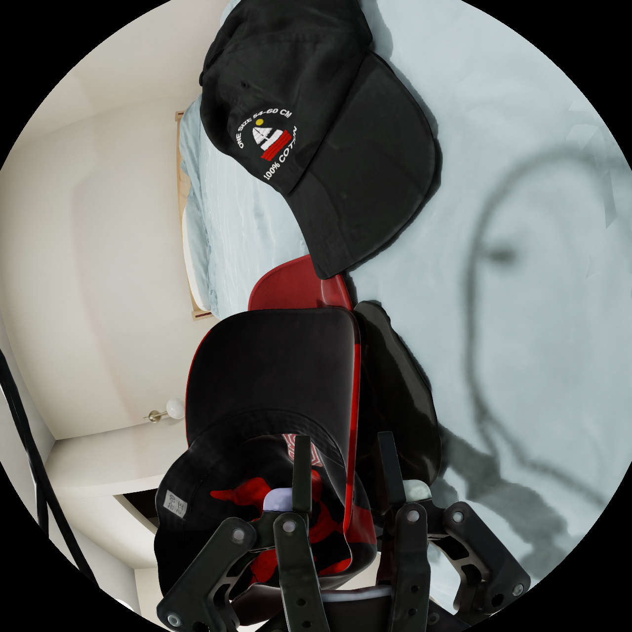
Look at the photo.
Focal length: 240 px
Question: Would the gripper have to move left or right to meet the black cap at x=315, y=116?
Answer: left

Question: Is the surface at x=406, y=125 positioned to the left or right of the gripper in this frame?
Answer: right

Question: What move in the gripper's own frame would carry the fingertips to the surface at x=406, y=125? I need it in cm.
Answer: 3.2 cm to the right / 14.8 cm up / 6.3 cm forward

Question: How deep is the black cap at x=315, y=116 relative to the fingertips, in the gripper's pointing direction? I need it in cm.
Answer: approx. 9.3 cm

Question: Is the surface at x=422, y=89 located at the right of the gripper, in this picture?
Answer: yes

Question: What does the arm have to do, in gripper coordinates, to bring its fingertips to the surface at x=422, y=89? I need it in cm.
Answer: 4.4 cm to the right / 17.4 cm up / 6.6 cm forward

